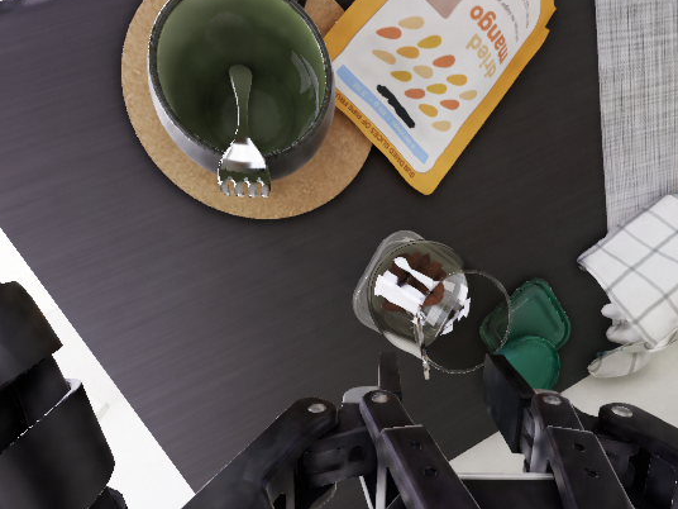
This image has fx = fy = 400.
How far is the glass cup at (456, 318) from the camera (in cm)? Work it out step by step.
Physical size ≈ 11.0 cm
Opposite edges: (376, 264), (501, 348)
Apparent size = √((501 − 376)² + (348 − 264)²) = 151 px
Distance from the camera = focal length × physical size ÷ apparent size = 400 × 11.0 ÷ 151 = 29.1 cm
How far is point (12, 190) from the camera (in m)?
0.277
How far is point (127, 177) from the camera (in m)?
0.295
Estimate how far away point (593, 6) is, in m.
0.376
